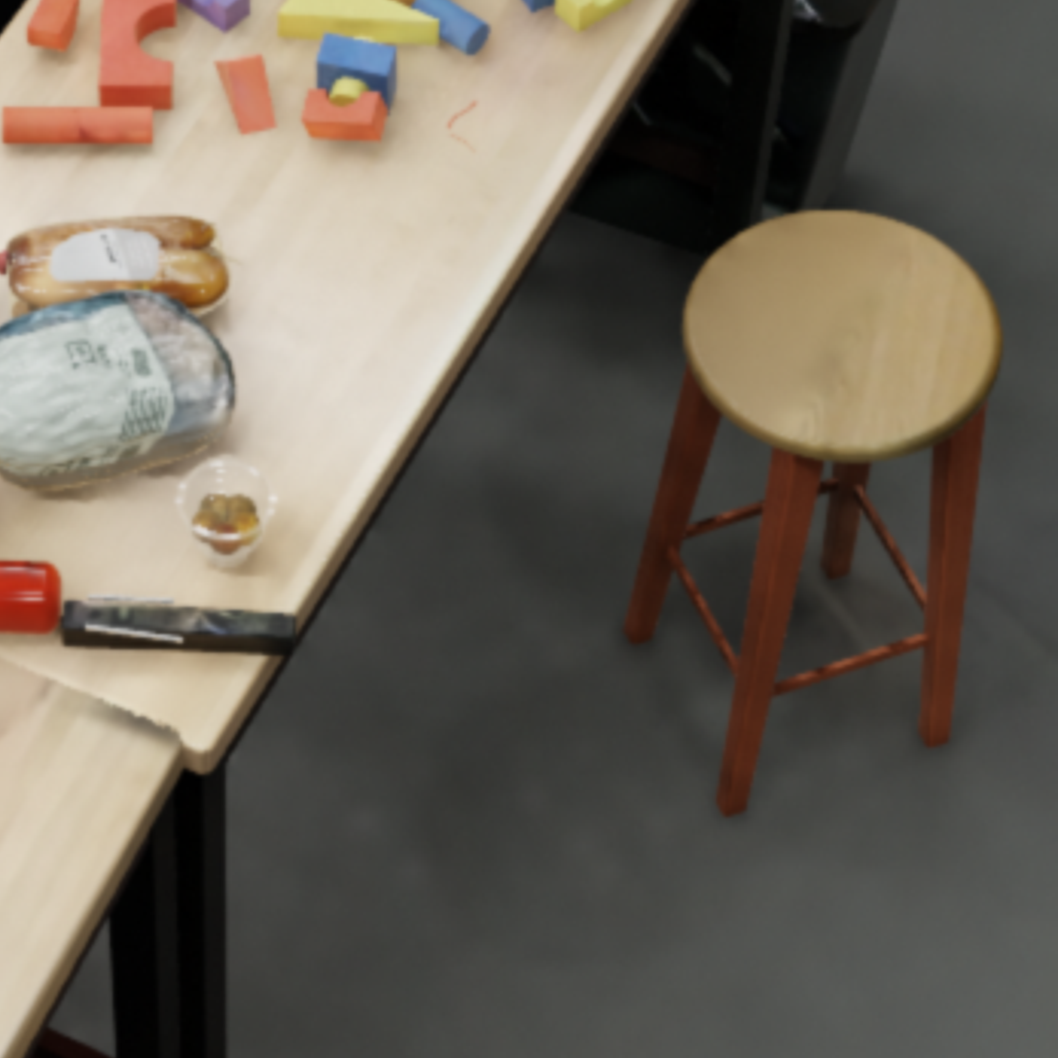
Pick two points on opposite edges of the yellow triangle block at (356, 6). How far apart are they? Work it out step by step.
Physical size ~ 13.6 cm
Opposite edges: (284, 3), (417, 9)
Apparent size = sqrt((417 - 284)**2 + (9 - 3)**2) = 133 px
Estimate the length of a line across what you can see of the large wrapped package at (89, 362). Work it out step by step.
Physical size ~ 17.3 cm
Opposite edges: (72, 301), (122, 475)
Apparent size = sqrt((122 - 72)**2 + (475 - 301)**2) = 181 px
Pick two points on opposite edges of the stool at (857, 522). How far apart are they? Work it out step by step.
Physical size ~ 36.9 cm
Opposite edges: (655, 495), (972, 538)
Apparent size = sqrt((972 - 655)**2 + (538 - 495)**2) = 320 px
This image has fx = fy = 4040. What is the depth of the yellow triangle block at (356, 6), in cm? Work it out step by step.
Depth = focal length * physical size / apparent size = 4040 * 13.6 / 133 = 413.1 cm
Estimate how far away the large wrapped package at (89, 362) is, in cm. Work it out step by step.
Depth = focal length * physical size / apparent size = 4040 * 17.3 / 181 = 386.1 cm
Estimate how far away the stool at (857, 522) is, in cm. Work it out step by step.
Depth = focal length * physical size / apparent size = 4040 * 36.9 / 320 = 465.9 cm
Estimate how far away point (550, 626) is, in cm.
490.9
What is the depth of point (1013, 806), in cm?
472.1
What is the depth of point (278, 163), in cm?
404.2
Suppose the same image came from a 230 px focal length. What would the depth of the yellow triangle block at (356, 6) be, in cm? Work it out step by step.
Depth = focal length * physical size / apparent size = 230 * 13.6 / 133 = 23.5 cm
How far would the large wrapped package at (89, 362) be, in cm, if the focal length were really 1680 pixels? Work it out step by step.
Depth = focal length * physical size / apparent size = 1680 * 17.3 / 181 = 160.6 cm
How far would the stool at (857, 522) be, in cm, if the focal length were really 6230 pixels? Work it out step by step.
Depth = focal length * physical size / apparent size = 6230 * 36.9 / 320 = 718.4 cm
